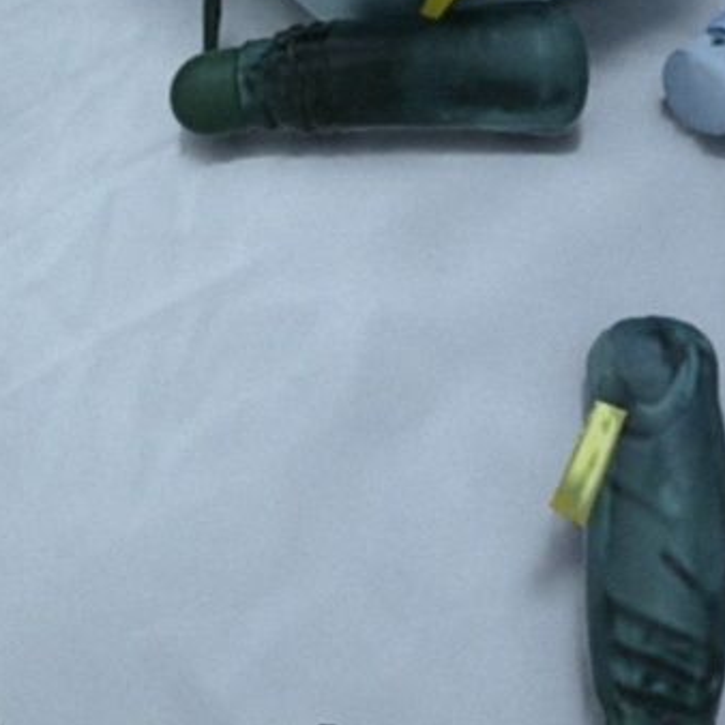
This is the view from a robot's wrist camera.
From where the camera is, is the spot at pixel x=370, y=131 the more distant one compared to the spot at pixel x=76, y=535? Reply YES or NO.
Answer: YES
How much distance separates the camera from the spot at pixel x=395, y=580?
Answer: approx. 24.0 cm
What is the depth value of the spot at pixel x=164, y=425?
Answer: approx. 26.8 cm
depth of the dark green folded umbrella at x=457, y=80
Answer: approx. 27.7 cm
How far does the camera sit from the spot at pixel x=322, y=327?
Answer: approx. 27.8 cm
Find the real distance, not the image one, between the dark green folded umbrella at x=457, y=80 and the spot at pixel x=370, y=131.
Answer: approx. 5.2 cm
